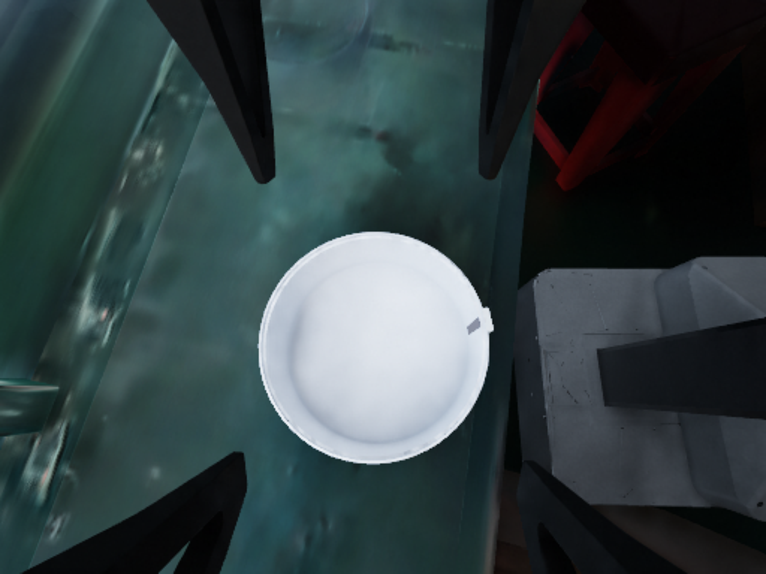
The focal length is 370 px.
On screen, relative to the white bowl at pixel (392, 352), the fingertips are lower.
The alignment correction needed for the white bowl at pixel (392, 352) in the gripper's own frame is 1 millimeter left and 81 millimeters down.
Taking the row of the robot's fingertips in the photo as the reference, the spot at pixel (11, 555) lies below it.
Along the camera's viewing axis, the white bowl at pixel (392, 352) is 342 millimeters out.
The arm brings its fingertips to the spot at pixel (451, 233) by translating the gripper 56 millimeters right, 18 millimeters up and 294 millimeters forward.
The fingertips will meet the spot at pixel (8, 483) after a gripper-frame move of 336 millimeters left, 180 millimeters down and 150 millimeters forward.
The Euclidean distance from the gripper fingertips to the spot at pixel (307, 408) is 231 millimeters.
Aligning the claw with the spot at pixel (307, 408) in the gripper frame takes 75 millimeters left and 118 millimeters down.
